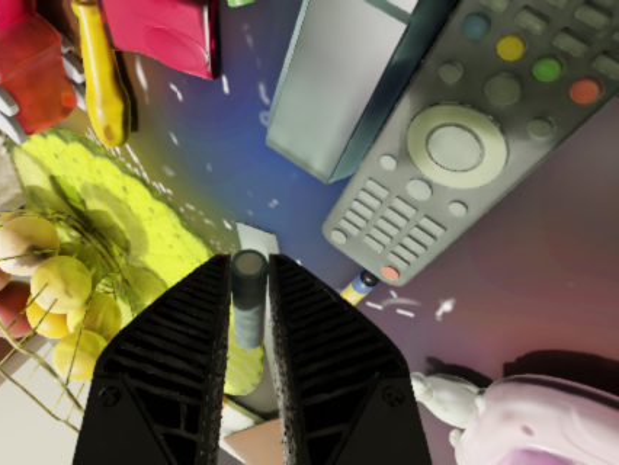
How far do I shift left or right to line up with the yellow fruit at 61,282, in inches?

Left 5.8 in.

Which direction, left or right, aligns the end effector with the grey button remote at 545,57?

Right.

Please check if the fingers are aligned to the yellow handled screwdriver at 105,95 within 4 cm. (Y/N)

N.

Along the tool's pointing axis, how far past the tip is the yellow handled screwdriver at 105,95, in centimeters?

15.4 cm.

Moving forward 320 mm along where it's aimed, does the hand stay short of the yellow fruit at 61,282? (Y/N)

N.

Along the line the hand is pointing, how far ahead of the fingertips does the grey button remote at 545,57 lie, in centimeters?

2.2 cm.

